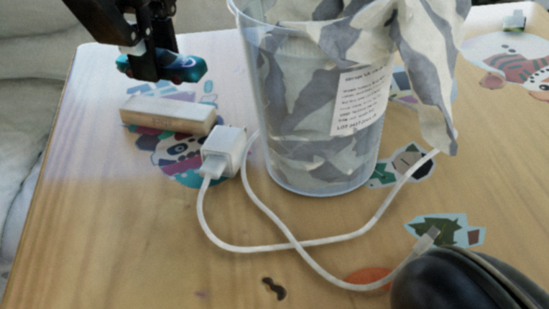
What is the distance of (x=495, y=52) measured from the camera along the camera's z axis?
1.873 feet

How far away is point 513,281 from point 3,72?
1.74 m

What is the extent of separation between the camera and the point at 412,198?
417 millimetres

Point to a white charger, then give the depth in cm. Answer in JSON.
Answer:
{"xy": [221, 140], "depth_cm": 43.9}

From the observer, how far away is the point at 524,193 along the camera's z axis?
414 mm

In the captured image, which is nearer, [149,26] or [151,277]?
[151,277]

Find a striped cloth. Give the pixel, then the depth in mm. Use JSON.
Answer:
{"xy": [404, 9], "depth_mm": 305}

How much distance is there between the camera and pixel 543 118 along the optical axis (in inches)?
19.01

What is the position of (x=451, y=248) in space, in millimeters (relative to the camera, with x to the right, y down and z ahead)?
(90, 48, 302)

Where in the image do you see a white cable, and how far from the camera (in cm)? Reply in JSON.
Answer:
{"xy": [426, 243], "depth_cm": 34.0}

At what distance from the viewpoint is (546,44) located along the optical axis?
22.75 inches

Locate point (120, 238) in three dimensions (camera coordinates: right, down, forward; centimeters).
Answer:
(-10.2, 5.6, 40.3)

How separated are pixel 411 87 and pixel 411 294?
111mm

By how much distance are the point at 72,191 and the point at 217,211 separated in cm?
11.1

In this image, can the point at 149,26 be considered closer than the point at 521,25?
Yes

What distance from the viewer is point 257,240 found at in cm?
39.4

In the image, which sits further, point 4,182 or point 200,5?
point 200,5

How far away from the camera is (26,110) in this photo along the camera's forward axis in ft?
5.57

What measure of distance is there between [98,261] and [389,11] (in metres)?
0.24

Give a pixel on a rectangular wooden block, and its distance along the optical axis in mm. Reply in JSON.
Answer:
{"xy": [167, 116], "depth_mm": 488}

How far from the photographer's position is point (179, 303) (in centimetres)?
35.8
